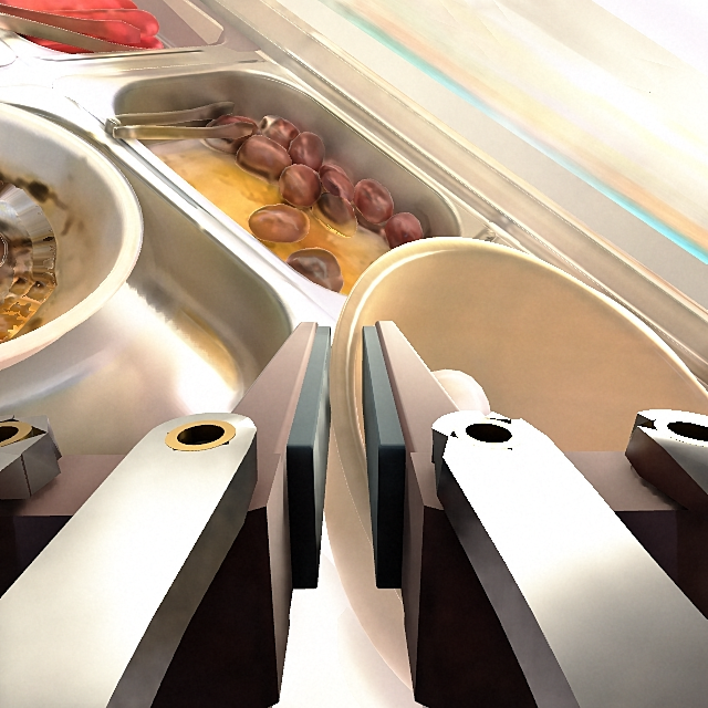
If I'm looking through this camera, how far away is the brown sausage near 298,186? Measure in mm.
474

Distance, the brown sausage near 298,186 to the point at 211,285? Measure in mm.
184

The point at 468,58 or the point at 221,21: which one is nearer the camera?
point at 468,58

What's nearer the camera in this picture, the point at 211,285 or the point at 357,489?
point at 357,489

Please report the distance between the lens and the point at 186,393. Measure in mm.
311

Depth to the point at 393,382, please. Measure in mm.
69

Tell me how far into the scene the point at 315,340 sits, measured from the camera. Measure in mm.
95

